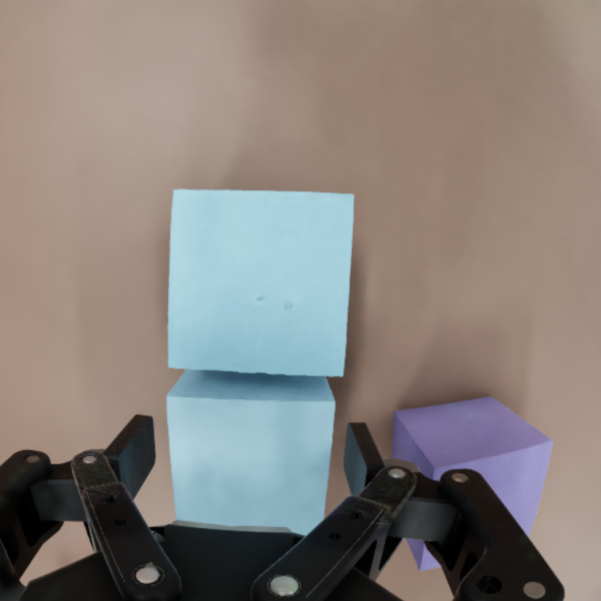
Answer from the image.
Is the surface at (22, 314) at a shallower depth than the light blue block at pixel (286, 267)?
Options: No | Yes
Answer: No
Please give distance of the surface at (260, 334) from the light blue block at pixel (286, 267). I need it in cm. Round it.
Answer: 2 cm
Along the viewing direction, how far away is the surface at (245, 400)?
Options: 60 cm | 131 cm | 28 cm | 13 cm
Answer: 13 cm
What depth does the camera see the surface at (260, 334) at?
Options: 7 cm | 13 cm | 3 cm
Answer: 13 cm
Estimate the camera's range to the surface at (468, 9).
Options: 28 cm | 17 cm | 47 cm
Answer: 17 cm
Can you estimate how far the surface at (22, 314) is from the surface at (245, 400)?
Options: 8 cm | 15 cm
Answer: 15 cm
